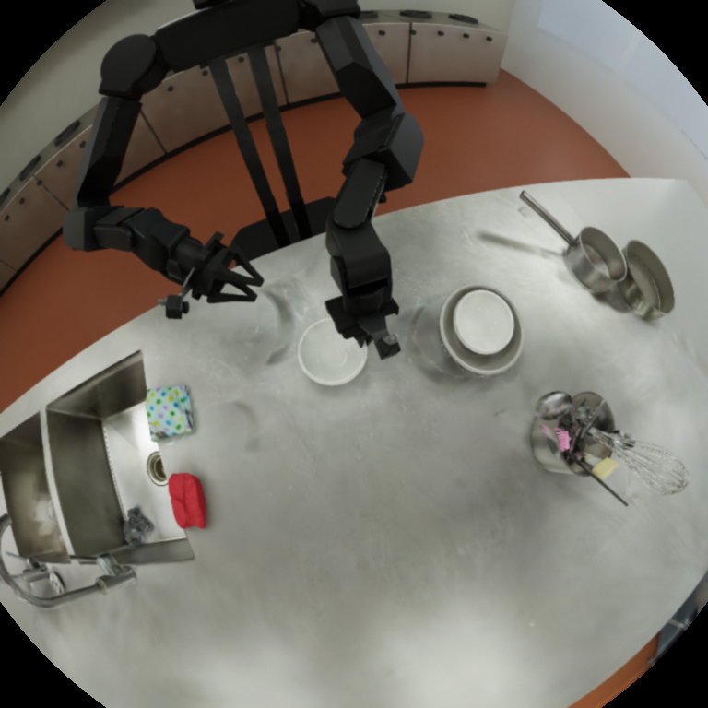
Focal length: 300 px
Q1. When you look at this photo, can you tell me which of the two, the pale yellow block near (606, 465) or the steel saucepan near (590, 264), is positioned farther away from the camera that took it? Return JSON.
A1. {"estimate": "steel saucepan"}

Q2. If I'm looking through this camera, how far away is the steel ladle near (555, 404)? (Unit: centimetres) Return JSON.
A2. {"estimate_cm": 38.1}

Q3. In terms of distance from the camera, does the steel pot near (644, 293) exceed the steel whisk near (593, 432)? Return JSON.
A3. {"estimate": true}

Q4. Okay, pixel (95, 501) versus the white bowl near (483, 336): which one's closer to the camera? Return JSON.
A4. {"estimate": "white bowl near (483, 336)"}

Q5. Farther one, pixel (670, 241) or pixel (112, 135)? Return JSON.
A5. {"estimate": "pixel (670, 241)"}

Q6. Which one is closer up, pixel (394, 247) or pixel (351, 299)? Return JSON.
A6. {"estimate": "pixel (351, 299)"}

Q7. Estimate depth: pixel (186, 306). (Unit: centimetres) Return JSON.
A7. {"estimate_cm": 36.0}

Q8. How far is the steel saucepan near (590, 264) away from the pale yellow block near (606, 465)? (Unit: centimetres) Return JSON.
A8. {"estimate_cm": 46.6}

